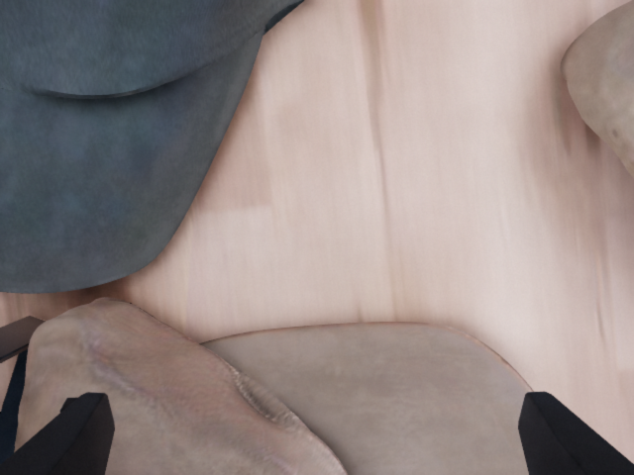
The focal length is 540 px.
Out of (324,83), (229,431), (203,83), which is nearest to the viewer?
(229,431)

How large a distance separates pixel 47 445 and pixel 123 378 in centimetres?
10.1

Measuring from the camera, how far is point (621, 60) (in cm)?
17.2

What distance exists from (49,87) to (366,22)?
124 millimetres

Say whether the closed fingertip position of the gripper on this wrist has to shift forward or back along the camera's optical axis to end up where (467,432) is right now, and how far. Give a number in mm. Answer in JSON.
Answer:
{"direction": "forward", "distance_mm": 91}

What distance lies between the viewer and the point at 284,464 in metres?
0.18

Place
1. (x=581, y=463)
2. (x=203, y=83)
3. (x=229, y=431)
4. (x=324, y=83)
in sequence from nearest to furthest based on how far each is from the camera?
(x=581, y=463) → (x=229, y=431) → (x=203, y=83) → (x=324, y=83)

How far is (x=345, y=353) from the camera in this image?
0.713ft

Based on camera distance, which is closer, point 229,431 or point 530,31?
point 229,431

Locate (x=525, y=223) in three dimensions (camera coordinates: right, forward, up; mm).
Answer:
(88, 229, 6)

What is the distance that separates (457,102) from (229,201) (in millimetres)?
104

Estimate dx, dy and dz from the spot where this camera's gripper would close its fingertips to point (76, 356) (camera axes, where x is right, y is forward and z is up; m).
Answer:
(-0.082, 0.081, -0.006)

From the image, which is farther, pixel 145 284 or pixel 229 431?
pixel 145 284

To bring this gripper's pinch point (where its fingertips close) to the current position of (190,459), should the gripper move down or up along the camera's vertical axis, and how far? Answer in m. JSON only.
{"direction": "down", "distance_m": 0.037}

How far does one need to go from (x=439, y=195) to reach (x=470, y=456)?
0.10 m

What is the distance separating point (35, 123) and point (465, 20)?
0.17 meters

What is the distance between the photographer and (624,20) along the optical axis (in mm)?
180

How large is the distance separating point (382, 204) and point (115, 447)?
13.5 centimetres

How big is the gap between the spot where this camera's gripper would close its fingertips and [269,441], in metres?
0.09

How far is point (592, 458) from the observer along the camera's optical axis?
8.5cm

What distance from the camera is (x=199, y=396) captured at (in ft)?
0.63

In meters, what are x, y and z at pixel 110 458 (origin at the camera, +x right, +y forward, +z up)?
(-0.068, 0.180, -0.073)

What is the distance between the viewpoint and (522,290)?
9.07 inches

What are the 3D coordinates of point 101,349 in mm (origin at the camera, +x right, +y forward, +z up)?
(-77, 195, -40)

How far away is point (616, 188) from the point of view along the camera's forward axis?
0.23 m

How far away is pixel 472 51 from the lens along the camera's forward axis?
0.23 meters
